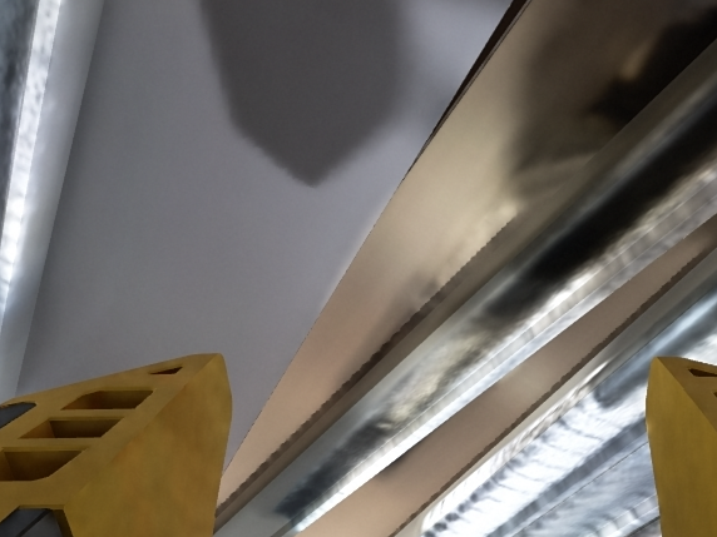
<question>What's the depth of the surface at (331, 503) in this frame? Roughly is fine.</question>
<answer>About 0.30 m</answer>
<question>is the surface at (151, 521) nearer to camera compared to the surface at (570, 378)
(Y/N)</question>
<answer>Y</answer>
<question>The surface at (198, 378) — depth? Roughly is fine.</question>
<answer>About 0.14 m</answer>
<question>Is the surface at (450, 394) more distant from the camera than 0.1 m? (Y/N)</question>
<answer>Y</answer>
<question>Need depth of the surface at (713, 230) from the camera. Roughly is fine.</question>
<answer>About 0.18 m</answer>
